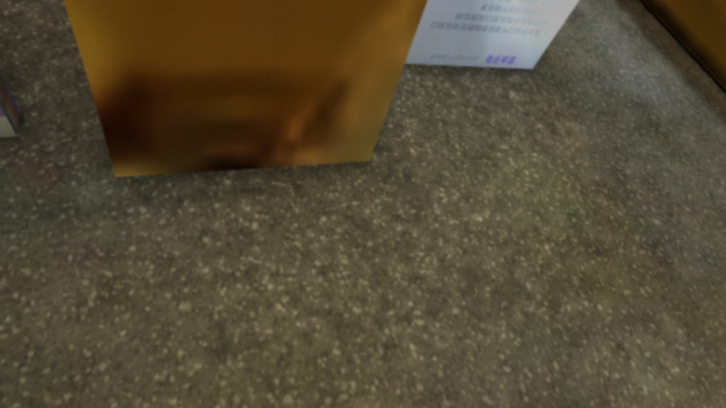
- Need the camera-distance difference: the surface at (374, 78) minus the surface at (184, 2).
(A) 39 cm
(B) 21 cm
(C) 11 cm
- C
- Is the distance from the camera to the surface at (286, 115) smaller than the distance from the camera to the surface at (327, 33)?
(A) No
(B) Yes
- A
- what is distance of the surface at (199, 111) to the camera
(A) 89 cm
(B) 43 cm
(C) 184 cm
(D) 380 cm
- B
- how far is the surface at (273, 85) from the surface at (374, 78) in real life
(A) 15 cm
(B) 10 cm
- B
- Give me the depth of the surface at (273, 85).
(A) 28 cm
(B) 43 cm
- B
- In this picture, how far from the camera is the surface at (267, 112)?
(A) 10 cm
(B) 22 cm
(C) 45 cm
- C
- How far from the surface at (286, 115) is the surface at (327, 33)?
(A) 10 cm
(B) 22 cm
(C) 47 cm
- A
